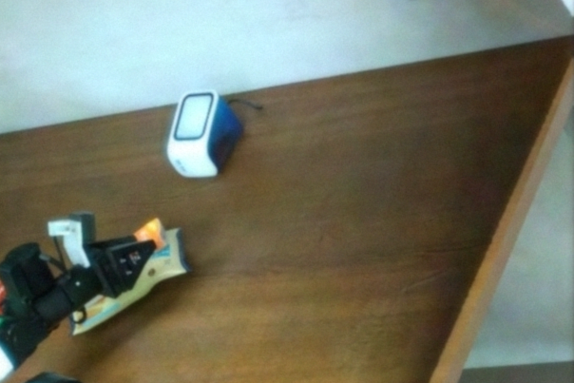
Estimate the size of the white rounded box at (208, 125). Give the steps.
Actual size ≈ 14.1 cm
Opposite edges: (195, 176), (217, 92)
Size in the image = √((217 - 195)² + (176 - 92)²) = 87 px
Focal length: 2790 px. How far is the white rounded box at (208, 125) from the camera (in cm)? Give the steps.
Distance from the camera = focal length × actual size / size in the image = 2790 × 14.1 / 87 = 452.2 cm
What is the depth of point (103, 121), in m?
4.822
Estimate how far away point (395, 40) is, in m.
4.329
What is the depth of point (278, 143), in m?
4.447
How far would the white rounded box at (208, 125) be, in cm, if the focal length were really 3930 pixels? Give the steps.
Distance from the camera = focal length × actual size / size in the image = 3930 × 14.1 / 87 = 636.9 cm
